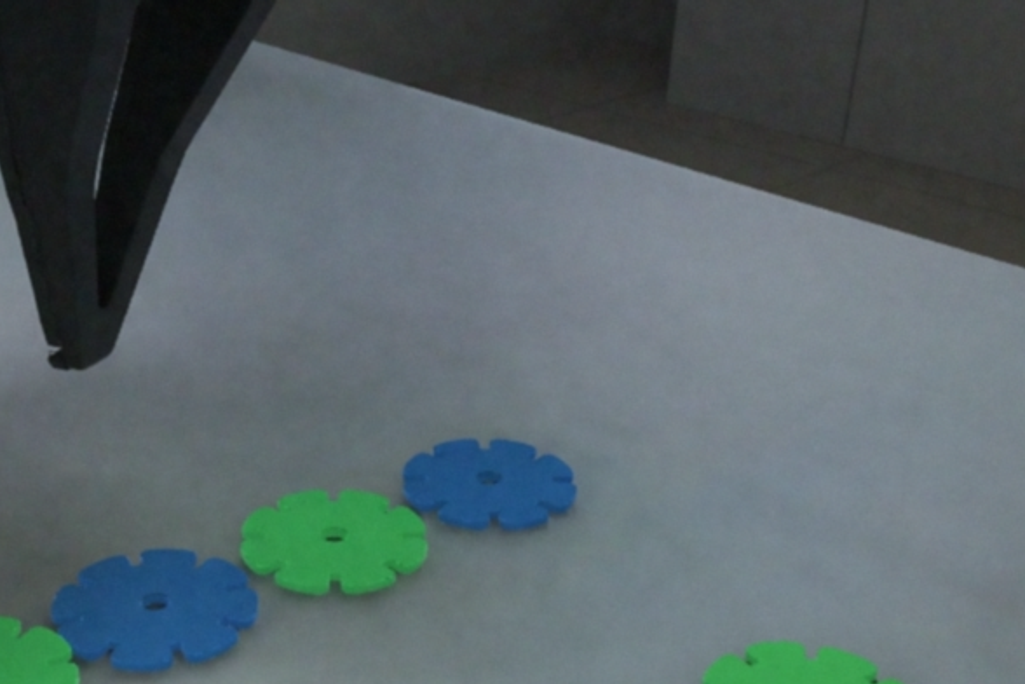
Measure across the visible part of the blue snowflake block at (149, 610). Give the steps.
Real span ≈ 3.2 cm
Edges: (57, 628), (254, 591)
Span in pixels = sqrt((254 - 57)^2 + (628 - 591)^2) = 200 px
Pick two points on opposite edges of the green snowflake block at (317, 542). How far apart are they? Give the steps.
Real span ≈ 3.2 cm
Edges: (242, 542), (426, 542)
Span in pixels = 426 - 242 = 184 px
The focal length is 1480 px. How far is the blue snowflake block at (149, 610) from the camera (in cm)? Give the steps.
Distance = focal length * real span / span in pixels = 1480 * 3.2 / 200 = 23.7 cm
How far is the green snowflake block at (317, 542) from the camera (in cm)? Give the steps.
Distance = focal length * real span / span in pixels = 1480 * 3.2 / 184 = 25.7 cm
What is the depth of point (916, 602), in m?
0.252
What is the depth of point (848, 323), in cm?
35.7
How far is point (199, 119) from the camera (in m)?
0.247
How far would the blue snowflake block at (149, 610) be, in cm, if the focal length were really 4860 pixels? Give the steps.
Distance = focal length * real span / span in pixels = 4860 * 3.2 / 200 = 77.8 cm
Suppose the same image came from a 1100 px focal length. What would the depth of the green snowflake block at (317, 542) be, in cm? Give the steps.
Distance = focal length * real span / span in pixels = 1100 * 3.2 / 184 = 19.1 cm
